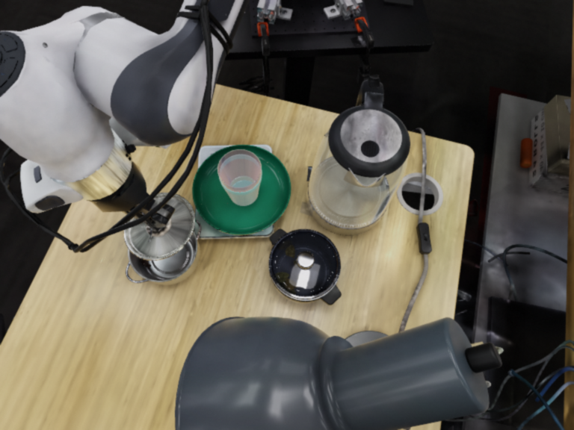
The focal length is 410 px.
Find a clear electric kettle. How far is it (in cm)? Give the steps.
Pixel: (350, 181)
Edges: (322, 138), (402, 178)
Span in the image = √((402 - 322)² + (178 - 138)²) = 89 px
Physical span ≈ 13.7 cm
Depth = focal length × physical span / span in the image = 410 × 13.7 / 89 = 63.1 cm
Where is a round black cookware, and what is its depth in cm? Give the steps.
Pixel: (315, 258)
Edges: (269, 264), (340, 264)
Span in the image = 340 - 269 = 71 px
Physical span ≈ 12.3 cm
Depth = focal length × physical span / span in the image = 410 × 12.3 / 71 = 71.0 cm
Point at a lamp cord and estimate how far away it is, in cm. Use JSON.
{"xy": [421, 225], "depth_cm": 78.2}
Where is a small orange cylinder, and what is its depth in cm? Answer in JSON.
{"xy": [526, 143], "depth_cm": 167.9}
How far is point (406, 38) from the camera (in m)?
1.063
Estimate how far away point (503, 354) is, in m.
1.392
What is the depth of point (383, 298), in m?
0.748
